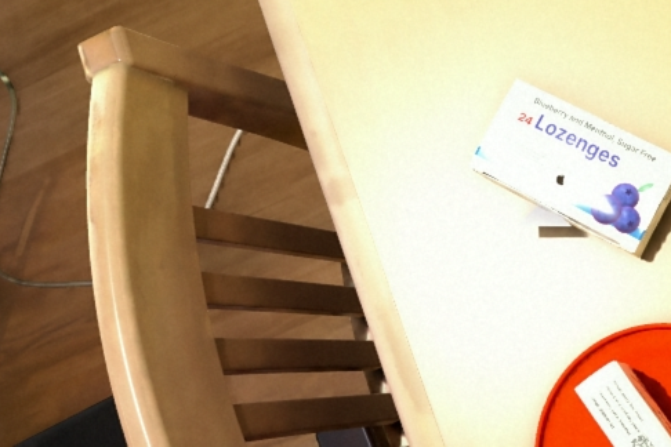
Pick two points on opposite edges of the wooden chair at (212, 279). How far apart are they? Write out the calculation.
Actual size: about 28.1 cm
Opposite edges: (129, 29), (265, 438)
Apparent size = sqrt((265 - 129)^2 + (438 - 29)^2) = 431 px
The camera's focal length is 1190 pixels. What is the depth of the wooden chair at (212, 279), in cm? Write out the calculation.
Depth = focal length * actual size / apparent size = 1190 * 28.1 / 431 = 77.6 cm
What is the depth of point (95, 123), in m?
0.737
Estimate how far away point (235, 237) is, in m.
0.836
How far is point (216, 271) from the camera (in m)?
1.653
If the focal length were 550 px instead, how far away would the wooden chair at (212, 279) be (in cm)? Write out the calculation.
Depth = focal length * actual size / apparent size = 550 * 28.1 / 431 = 35.9 cm
